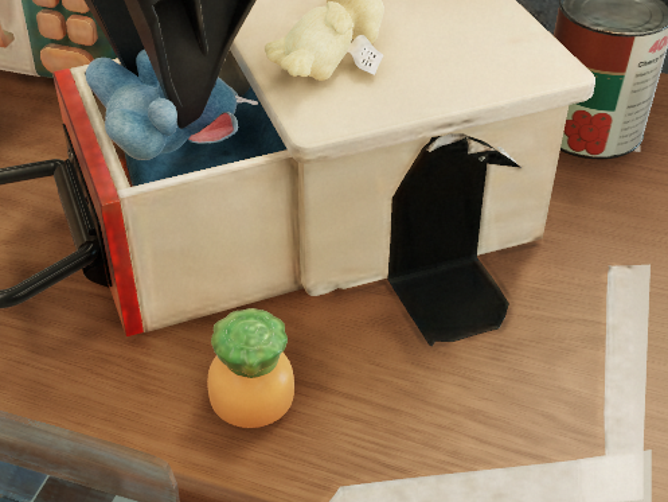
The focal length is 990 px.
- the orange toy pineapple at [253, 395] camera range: 42.0 centimetres
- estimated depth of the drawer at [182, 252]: 45.0 centimetres
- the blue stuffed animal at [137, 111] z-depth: 44.2 centimetres
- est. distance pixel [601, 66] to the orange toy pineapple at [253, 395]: 26.7 centimetres
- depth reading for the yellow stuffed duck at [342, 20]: 44.5 centimetres
